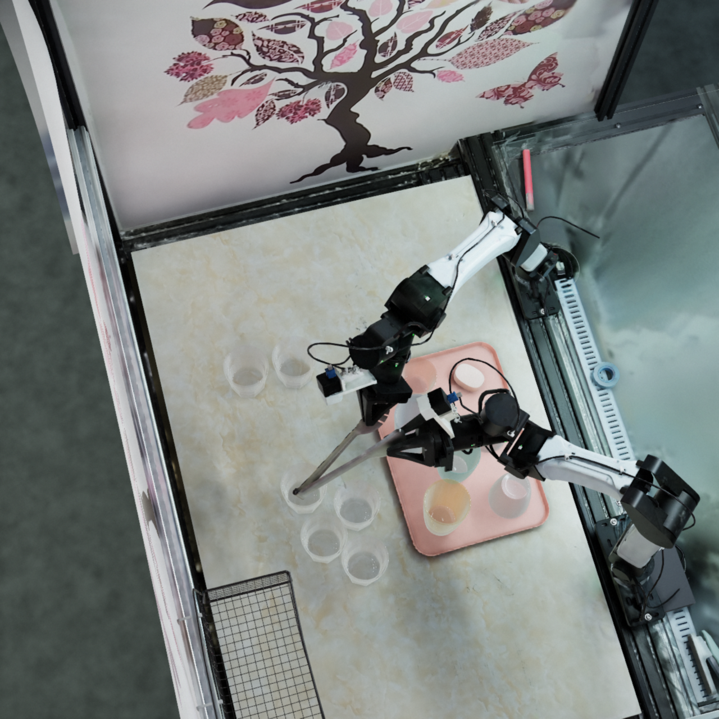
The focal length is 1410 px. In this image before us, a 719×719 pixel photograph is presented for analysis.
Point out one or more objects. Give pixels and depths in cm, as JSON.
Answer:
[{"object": "clear glass", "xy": [366, 553], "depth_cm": 256.6}, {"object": "yellow glass", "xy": [455, 505], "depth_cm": 256.7}]

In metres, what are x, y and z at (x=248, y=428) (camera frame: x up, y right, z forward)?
(-0.130, -0.209, 2.650)

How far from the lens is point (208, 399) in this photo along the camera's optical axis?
8.749 feet

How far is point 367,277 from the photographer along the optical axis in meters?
2.762

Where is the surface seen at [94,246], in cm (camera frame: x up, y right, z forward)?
(18.5, -43.5, 230.3)

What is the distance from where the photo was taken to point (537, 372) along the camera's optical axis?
2.704 meters

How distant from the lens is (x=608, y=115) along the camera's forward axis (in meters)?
2.895

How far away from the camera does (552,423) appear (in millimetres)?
2670

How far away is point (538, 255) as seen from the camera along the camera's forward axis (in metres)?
2.571

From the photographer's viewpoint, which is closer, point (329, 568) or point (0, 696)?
point (329, 568)

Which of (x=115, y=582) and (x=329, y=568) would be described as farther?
(x=115, y=582)

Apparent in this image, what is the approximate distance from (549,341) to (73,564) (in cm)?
130.0

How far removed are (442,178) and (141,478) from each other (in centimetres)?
89.7

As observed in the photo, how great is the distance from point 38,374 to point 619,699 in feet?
5.531

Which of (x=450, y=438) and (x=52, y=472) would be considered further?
(x=52, y=472)

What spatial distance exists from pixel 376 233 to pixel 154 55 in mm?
667

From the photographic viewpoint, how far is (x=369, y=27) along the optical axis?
2387mm

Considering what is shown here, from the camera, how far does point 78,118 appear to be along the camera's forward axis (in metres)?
2.348
